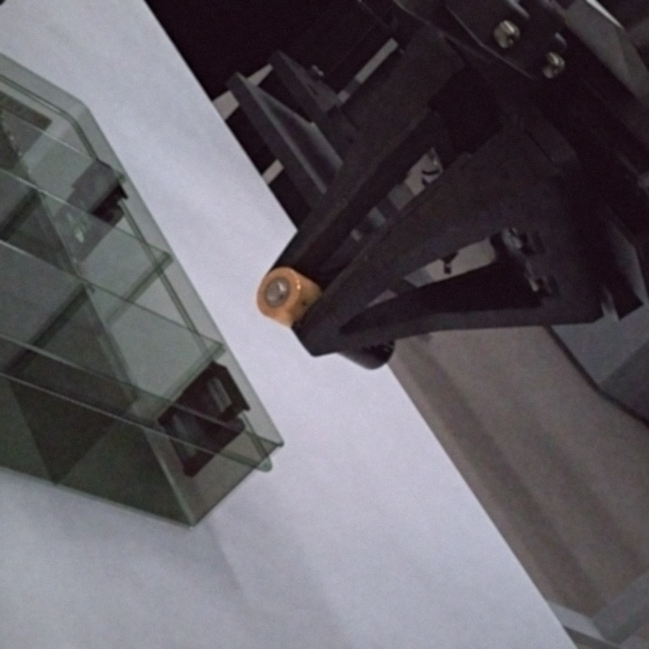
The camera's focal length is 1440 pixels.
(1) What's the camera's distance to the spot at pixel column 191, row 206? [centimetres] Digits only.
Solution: 73
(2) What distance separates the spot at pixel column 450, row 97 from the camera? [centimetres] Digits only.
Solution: 37
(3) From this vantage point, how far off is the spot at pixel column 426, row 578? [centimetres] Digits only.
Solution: 58
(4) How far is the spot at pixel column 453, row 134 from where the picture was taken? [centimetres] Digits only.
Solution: 39
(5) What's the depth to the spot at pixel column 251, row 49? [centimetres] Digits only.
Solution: 220
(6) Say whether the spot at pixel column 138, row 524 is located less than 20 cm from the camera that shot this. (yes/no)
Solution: No
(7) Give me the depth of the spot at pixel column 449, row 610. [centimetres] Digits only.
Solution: 57
